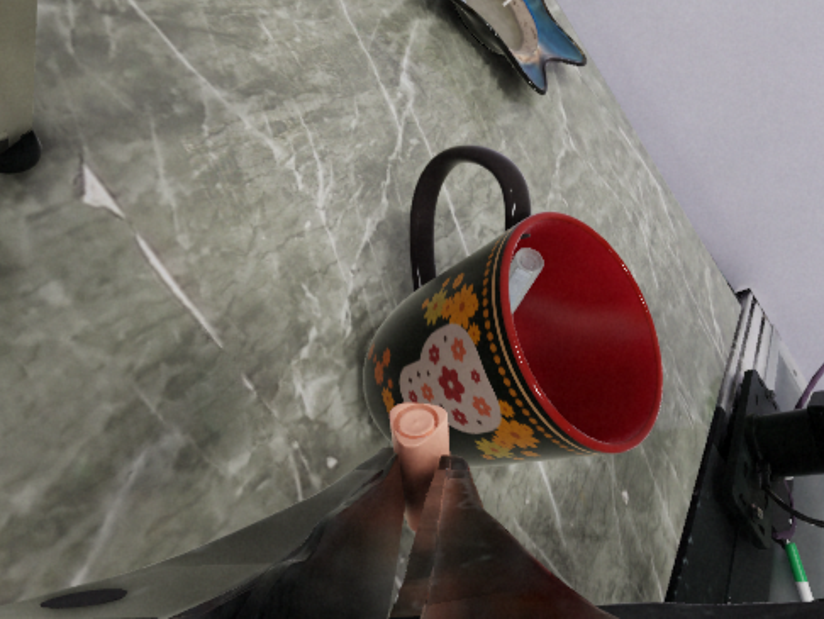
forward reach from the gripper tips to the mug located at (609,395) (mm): 105
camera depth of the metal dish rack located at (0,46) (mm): 153
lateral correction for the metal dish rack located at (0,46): left
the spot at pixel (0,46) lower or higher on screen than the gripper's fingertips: higher
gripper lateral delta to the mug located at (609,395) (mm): right 78
